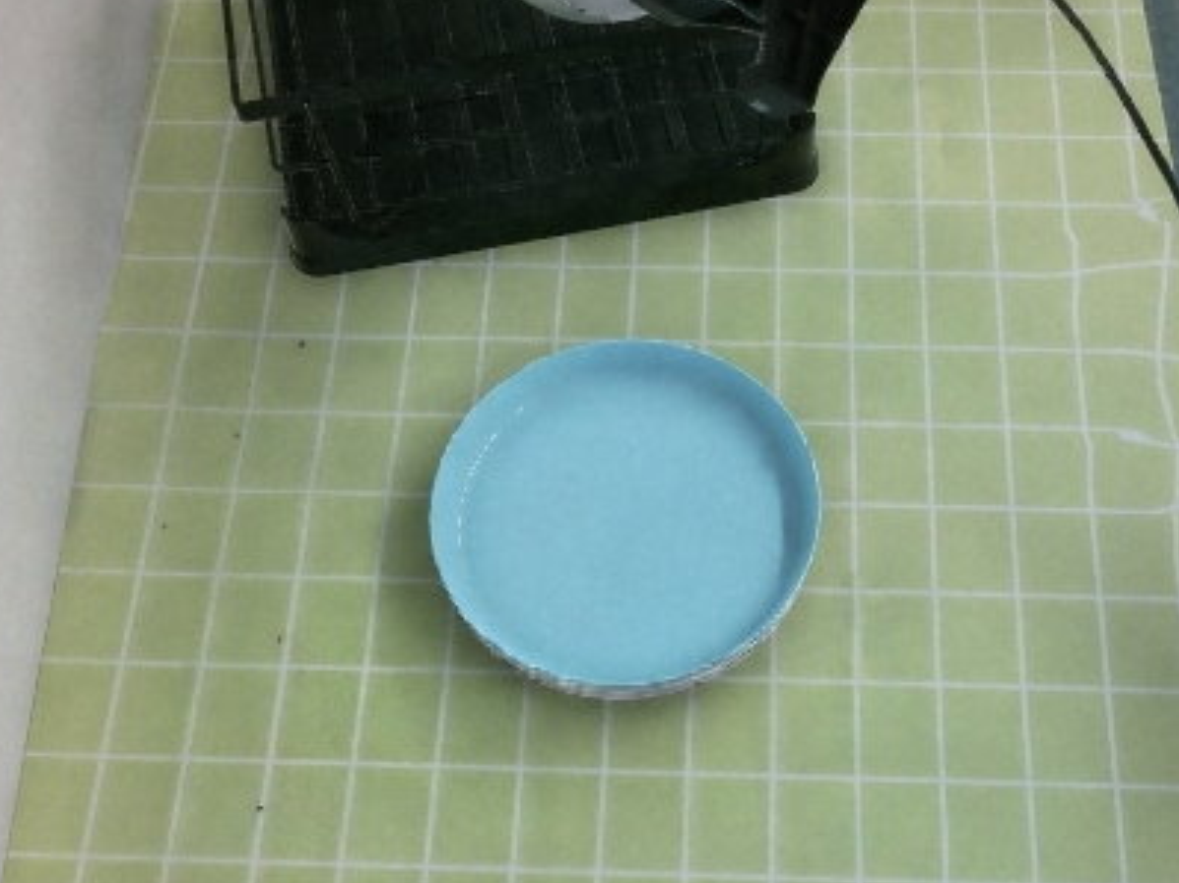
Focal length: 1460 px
Can the hand, opened 8 centimetres, get around the blue plate at (692, 512)? Answer yes or no.
Answer:
No
Distance between the blue plate at (692, 512) and the black dish rack at (332, 95) please
Report lengths in centimetres. Just the number.
Answer:
25.9
